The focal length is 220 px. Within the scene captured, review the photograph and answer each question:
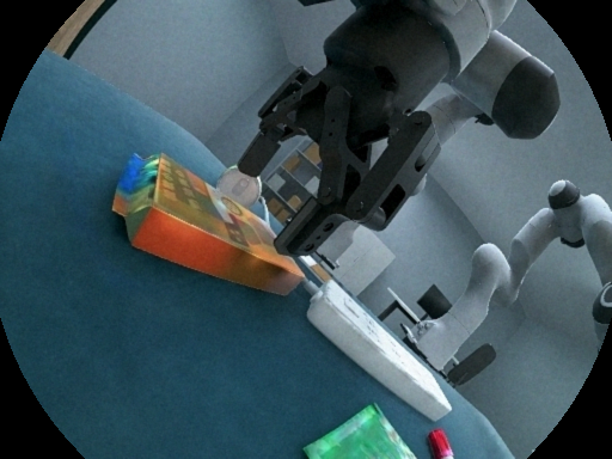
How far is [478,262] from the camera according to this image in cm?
48.4

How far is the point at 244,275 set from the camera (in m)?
0.144

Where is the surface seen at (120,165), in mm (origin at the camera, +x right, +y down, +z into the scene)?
(-142, -49, 120)

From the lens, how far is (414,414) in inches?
5.99

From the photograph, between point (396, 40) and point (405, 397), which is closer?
point (396, 40)

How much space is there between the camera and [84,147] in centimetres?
8.9

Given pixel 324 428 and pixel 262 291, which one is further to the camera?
pixel 262 291

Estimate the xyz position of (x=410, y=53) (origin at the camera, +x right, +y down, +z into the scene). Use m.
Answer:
(0.054, -0.091, 0.079)

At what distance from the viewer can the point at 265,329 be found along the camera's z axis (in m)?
0.127

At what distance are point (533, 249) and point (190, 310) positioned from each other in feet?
2.555

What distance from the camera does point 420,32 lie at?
0.235ft

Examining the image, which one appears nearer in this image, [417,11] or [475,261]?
[417,11]

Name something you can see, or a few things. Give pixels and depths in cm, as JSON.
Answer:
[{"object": "white power strip", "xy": [402, 373], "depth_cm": 16.5}]

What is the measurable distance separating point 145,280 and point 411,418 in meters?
0.249

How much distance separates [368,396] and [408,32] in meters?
0.247

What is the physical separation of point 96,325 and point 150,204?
0.058 metres

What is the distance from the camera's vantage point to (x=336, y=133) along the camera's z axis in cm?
10.1

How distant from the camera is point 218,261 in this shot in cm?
12.4
